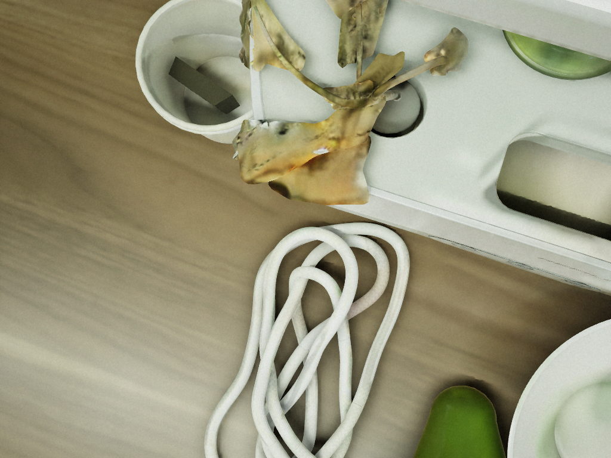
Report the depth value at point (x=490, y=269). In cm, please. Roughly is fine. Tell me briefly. Roughly 35 cm.
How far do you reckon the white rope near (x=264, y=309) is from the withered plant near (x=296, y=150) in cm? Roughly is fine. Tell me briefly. Best guess: 15 cm.
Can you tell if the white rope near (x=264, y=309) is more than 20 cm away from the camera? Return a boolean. True
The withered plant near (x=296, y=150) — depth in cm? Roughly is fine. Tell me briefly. Approximately 20 cm.
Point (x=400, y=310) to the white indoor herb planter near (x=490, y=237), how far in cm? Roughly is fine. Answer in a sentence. My estimate is 13 cm.
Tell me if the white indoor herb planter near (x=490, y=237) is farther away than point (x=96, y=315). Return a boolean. False
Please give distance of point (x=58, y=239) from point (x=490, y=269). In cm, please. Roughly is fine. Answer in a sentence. I get 22 cm.
